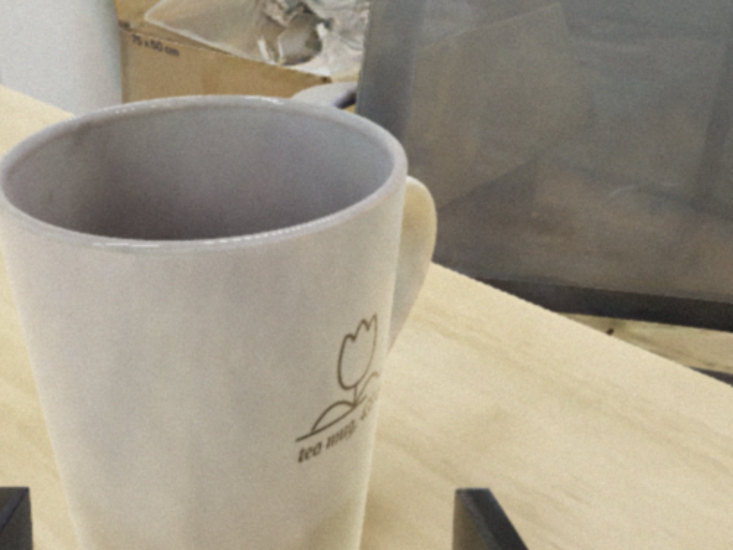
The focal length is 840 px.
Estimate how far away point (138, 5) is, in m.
1.65
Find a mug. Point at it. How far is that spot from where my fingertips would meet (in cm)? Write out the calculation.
Where the fingertips would meet: at (245, 503), depth ≈ 18.4 cm
Mug: at (220, 439), depth ≈ 15.6 cm
Forward = object depth - fingertip depth = 15.6 - 18.4 = -2.8 cm
Right of the fingertips ≈ -0.4 cm
Down from the fingertips ≈ -2.1 cm
Total distance = √(forward² + right² + down²) = √((-2.8)² + (-0.4)² + (-2.1)²) = 3.5 cm
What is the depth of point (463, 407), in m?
0.30
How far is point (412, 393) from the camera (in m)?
0.31
